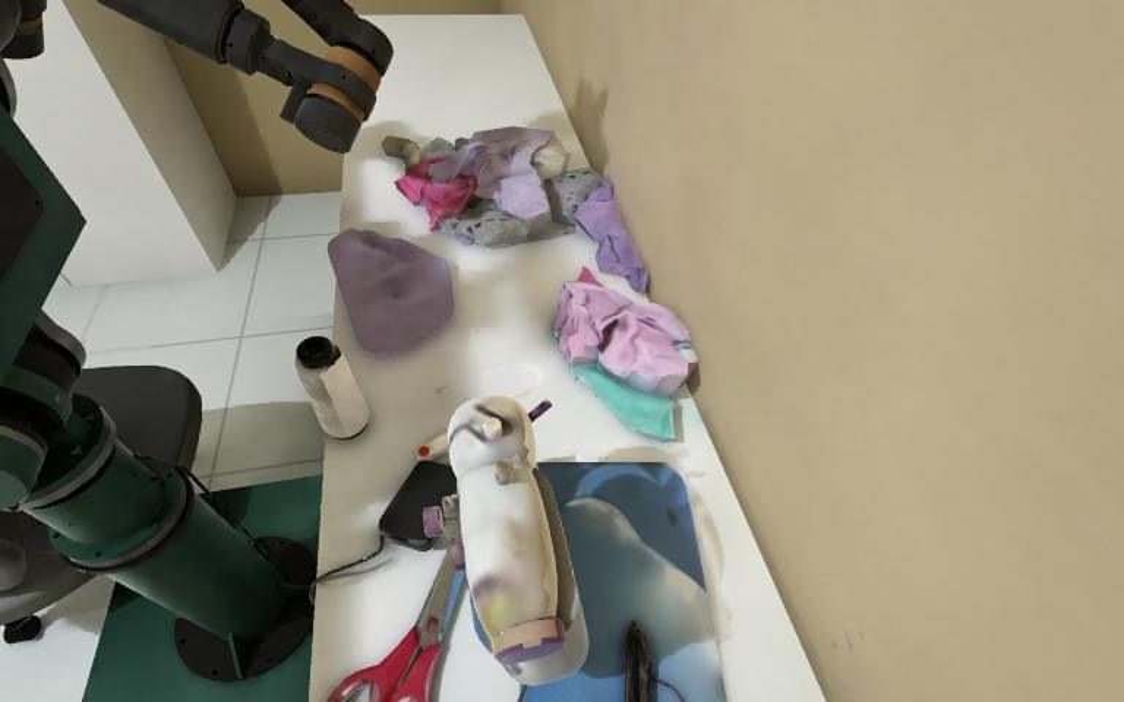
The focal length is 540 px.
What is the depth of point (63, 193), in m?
0.51
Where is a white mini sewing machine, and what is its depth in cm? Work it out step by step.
Location: (493, 440)
Endpoints: (486, 396), (533, 685)
Apparent span = √((533 - 486)² + (685 - 396)²) = 293 px
True span ≈ 21.5 cm
Distance from the camera = focal length · true span / apparent span = 540 · 21.5 / 293 = 39.6 cm
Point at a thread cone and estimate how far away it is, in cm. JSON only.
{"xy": [327, 373], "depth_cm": 52.7}
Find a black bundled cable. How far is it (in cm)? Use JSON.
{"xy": [643, 676], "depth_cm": 47.1}
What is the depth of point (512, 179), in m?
0.86
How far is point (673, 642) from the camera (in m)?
0.50
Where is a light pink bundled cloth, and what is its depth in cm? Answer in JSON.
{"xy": [612, 334], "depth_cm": 67.1}
